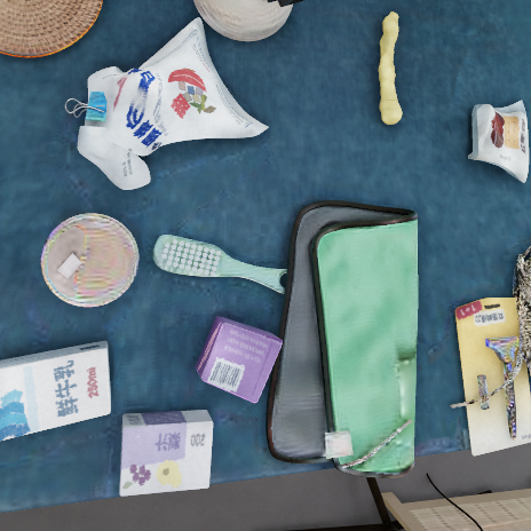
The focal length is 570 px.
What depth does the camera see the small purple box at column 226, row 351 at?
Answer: 56.3 cm.
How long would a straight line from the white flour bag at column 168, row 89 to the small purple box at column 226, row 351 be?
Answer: 26.4 cm.
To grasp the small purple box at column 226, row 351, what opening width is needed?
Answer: 7.5 cm.
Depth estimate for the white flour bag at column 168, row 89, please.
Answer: 55.0 cm.
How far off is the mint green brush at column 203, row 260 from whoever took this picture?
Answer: 59.0 cm.
